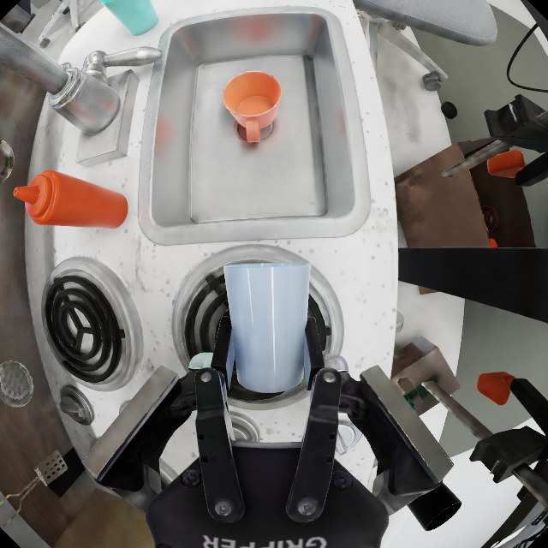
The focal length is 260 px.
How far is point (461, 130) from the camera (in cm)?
67.6
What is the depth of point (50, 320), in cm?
18.4
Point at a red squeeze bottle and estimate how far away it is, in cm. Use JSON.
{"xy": [58, 208], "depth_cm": 11.0}
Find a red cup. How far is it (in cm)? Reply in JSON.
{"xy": [254, 93], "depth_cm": 23.2}
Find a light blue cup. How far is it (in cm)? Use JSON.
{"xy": [276, 348], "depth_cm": 12.0}
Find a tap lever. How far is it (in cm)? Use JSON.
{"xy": [106, 60], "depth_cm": 13.5}
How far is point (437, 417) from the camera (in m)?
0.78
